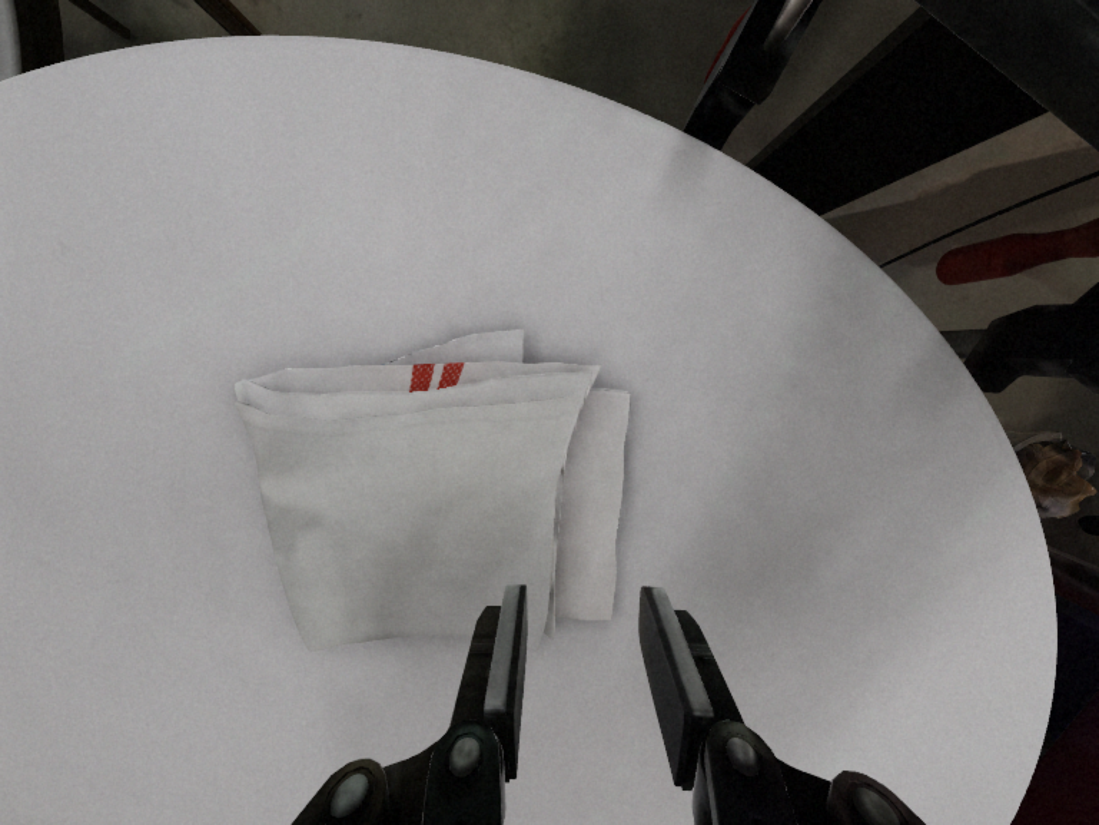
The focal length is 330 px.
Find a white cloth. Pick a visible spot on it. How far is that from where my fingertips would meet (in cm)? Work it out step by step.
Where the fingertips would meet: pixel (581, 608), depth ≈ 10.7 cm
White cloth: pixel (472, 473), depth ≈ 15.8 cm
Forward = object depth - fingertip depth = 15.8 - 10.7 = 5.1 cm
Right of the fingertips ≈ -4.7 cm
Down from the fingertips ≈ -3.4 cm
Distance = sqrt(forward^2 + right^2 + down^2) = sqrt(5.1^2 + (-4.7)^2 + (-3.4)^2) = 7.7 cm
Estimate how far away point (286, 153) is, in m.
0.146
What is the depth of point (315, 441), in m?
0.154
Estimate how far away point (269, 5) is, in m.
0.714
